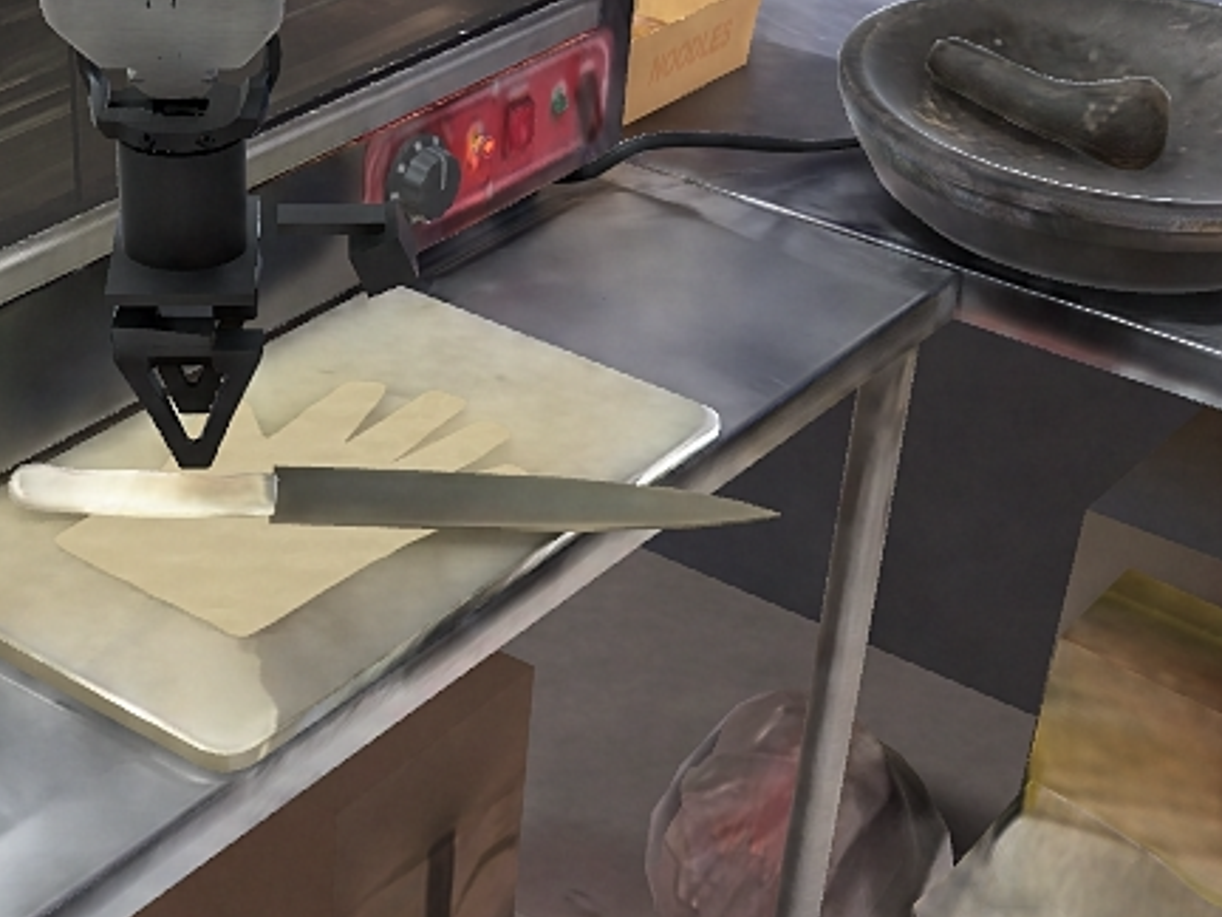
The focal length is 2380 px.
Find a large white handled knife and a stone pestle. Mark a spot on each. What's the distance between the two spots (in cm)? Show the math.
Large white handled knife: at (117, 488), depth ~ 115.0 cm
Stone pestle: at (1107, 134), depth ~ 146.6 cm
Offset across the image ~ 62.4 cm
Depth offset = 146.6 - 115.0 = 31.6 cm
Straight-line distance = sqrt(offset across the image**2 + depth offset**2) = sqrt(62.4**2 + 31.6**2) = 69.9 cm
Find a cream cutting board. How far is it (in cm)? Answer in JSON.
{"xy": [43, 629], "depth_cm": 108.1}
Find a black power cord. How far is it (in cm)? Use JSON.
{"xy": [623, 154], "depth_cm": 147.9}
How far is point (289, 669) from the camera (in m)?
1.064
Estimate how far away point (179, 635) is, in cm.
108.2
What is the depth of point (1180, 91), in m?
1.550
